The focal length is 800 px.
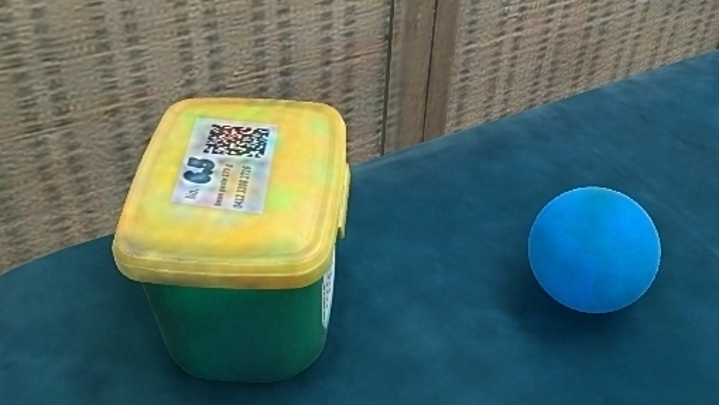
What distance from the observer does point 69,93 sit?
62.5 centimetres

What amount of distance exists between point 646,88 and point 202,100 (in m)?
0.27

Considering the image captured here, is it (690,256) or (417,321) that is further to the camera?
(690,256)

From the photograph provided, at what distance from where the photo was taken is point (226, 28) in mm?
654

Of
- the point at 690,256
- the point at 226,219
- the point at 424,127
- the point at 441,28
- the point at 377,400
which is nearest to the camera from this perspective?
the point at 226,219

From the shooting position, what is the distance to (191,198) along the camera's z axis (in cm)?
26.8

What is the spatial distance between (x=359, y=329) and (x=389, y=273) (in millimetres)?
34

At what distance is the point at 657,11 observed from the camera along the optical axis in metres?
0.92

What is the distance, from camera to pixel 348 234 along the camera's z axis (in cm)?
35.7

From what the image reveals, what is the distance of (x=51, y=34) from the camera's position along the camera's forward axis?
59.0 centimetres

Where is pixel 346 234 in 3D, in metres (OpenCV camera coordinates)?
(-0.006, 0.014, 0.357)

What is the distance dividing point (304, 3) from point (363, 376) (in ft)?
1.46

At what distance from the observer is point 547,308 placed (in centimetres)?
32.9

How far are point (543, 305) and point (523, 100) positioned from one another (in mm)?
597

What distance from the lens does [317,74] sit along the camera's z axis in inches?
28.60

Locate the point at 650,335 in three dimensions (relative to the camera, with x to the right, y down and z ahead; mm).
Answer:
(117, 53, 320)

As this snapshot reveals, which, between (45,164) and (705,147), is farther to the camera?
(45,164)
